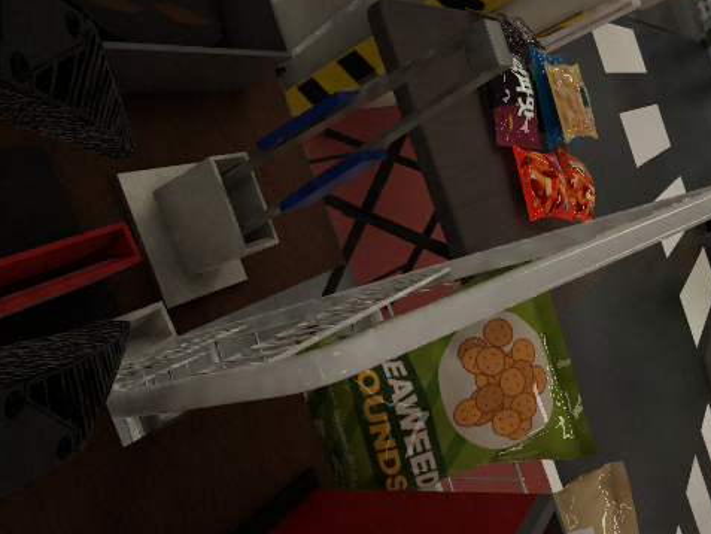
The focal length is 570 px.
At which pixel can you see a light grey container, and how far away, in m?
(179, 228), 0.366 m

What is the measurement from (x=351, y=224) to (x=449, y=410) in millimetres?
1583

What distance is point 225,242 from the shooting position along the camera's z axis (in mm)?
343

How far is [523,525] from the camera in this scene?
11.22 inches

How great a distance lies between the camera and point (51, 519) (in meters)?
0.289

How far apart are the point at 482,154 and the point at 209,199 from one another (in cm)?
97.3

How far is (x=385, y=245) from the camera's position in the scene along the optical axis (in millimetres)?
2111

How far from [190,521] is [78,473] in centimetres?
7.7

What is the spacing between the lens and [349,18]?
1.694 metres

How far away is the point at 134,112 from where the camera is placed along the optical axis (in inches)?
15.11

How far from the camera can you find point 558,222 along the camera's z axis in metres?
1.468

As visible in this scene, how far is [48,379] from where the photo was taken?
140 millimetres

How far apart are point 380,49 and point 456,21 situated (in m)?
0.318

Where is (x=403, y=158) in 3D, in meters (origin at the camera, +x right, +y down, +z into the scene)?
(0.152, -0.345, 1.835)

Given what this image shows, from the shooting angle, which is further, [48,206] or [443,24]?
[443,24]

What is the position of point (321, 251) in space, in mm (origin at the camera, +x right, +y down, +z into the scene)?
(-29, -13, 491)

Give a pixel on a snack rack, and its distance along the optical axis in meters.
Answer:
[617, 242], 0.321 meters

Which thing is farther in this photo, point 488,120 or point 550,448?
point 488,120

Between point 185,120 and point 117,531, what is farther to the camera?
point 185,120
